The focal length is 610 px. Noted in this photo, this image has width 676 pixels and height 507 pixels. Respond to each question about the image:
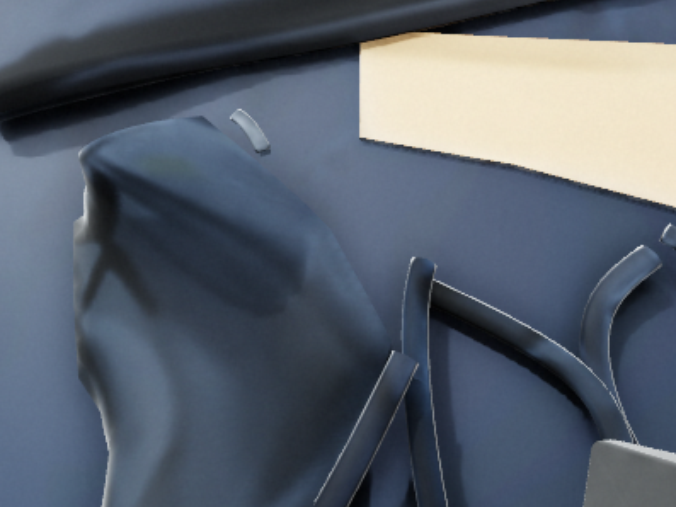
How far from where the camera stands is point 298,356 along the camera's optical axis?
0.139 metres

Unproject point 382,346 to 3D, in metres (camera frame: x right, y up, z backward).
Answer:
(0.010, -0.022, -0.145)

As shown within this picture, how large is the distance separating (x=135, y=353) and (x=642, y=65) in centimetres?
16.2

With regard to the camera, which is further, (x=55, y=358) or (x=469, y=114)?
(x=469, y=114)

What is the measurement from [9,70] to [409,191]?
0.111 m

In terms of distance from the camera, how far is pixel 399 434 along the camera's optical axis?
0.142 m

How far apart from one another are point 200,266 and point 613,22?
14.7cm

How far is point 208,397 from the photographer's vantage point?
0.410 ft

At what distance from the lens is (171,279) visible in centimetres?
13.4

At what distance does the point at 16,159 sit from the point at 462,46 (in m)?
0.131

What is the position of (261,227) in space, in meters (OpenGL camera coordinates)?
(-0.018, 0.006, -0.143)

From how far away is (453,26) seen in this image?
0.189 meters

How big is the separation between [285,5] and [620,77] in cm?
9.8

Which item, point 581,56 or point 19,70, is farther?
point 581,56

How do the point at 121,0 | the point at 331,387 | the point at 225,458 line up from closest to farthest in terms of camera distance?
1. the point at 225,458
2. the point at 331,387
3. the point at 121,0

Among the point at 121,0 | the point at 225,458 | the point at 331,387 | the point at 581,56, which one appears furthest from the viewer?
the point at 581,56

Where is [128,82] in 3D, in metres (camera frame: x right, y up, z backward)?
(-0.058, 0.047, -0.163)

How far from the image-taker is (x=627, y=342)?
0.513ft

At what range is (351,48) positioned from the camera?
0.183 meters

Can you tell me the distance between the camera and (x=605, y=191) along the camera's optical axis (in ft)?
0.563

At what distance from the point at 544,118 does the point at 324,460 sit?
4.40 inches

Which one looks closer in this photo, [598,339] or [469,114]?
[598,339]

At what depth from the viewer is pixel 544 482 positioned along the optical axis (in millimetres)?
141
